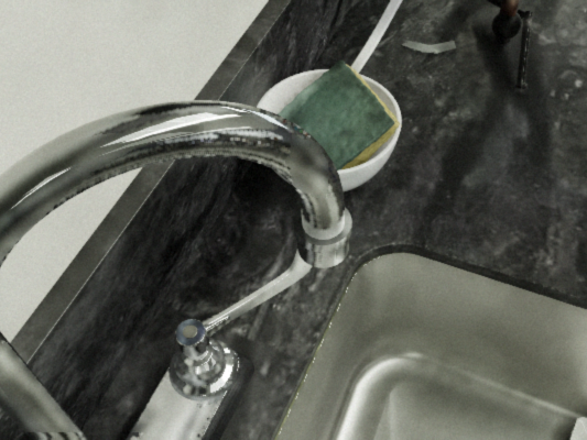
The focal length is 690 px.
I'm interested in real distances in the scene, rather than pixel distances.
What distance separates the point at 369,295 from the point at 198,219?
0.152 metres

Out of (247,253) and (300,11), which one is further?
(300,11)

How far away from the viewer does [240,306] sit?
427 millimetres

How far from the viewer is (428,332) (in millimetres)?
604

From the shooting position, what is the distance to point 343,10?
69.5 centimetres

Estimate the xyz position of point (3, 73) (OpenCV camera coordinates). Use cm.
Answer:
(-13.2, -6.7, 31.3)

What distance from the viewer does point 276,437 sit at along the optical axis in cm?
45.5

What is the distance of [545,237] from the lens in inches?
20.81

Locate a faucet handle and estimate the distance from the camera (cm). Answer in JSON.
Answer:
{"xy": [189, 341], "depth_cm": 41.4}

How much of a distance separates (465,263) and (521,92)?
196mm

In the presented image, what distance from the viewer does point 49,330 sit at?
38.0 centimetres

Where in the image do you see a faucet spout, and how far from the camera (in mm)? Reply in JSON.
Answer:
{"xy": [323, 212], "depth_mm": 259}

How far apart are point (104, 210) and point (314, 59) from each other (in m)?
0.309

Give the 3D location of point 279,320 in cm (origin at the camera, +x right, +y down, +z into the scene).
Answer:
(-1.0, 7.2, 49.5)

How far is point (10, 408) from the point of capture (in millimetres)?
260

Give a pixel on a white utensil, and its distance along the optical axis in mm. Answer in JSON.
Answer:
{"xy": [383, 21], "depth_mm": 566}

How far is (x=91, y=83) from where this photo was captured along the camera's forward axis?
1.233 ft

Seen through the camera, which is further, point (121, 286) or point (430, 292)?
point (430, 292)

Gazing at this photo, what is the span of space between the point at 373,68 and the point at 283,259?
0.232m

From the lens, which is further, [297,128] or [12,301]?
[12,301]

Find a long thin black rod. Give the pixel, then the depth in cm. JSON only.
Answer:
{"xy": [510, 19], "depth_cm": 64.3}
